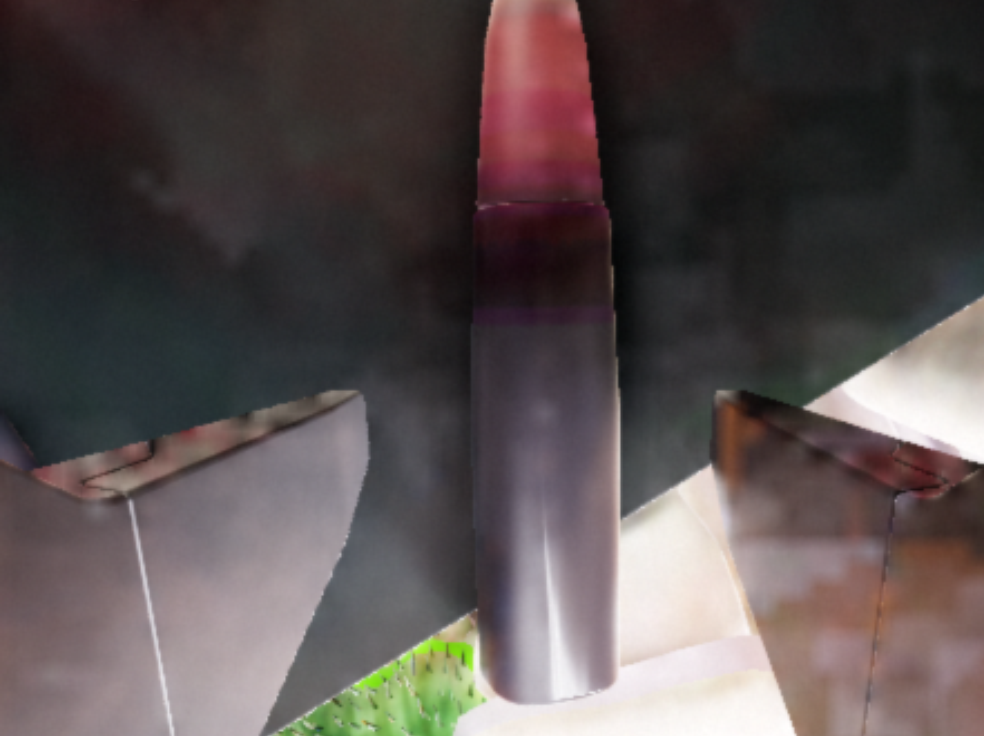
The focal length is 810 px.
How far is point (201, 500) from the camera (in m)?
0.071
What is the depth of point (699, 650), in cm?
34.9
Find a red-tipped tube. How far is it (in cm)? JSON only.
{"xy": [556, 527], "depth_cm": 11.7}
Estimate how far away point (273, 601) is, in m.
0.084
